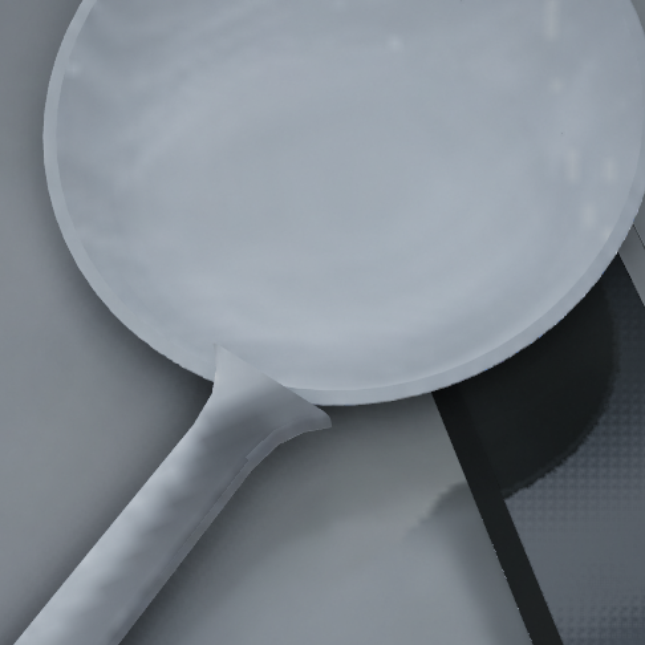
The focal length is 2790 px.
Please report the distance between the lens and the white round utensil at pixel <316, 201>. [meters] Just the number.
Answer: 0.557
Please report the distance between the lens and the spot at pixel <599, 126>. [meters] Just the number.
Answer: 0.542
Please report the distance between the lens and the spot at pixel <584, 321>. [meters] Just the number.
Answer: 0.546
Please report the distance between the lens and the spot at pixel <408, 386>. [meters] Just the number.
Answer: 0.509
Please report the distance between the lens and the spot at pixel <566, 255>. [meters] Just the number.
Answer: 0.533
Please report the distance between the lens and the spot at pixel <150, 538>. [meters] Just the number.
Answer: 0.498
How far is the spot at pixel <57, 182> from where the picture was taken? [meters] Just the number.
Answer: 0.532
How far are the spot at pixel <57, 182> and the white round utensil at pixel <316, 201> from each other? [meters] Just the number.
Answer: 0.056
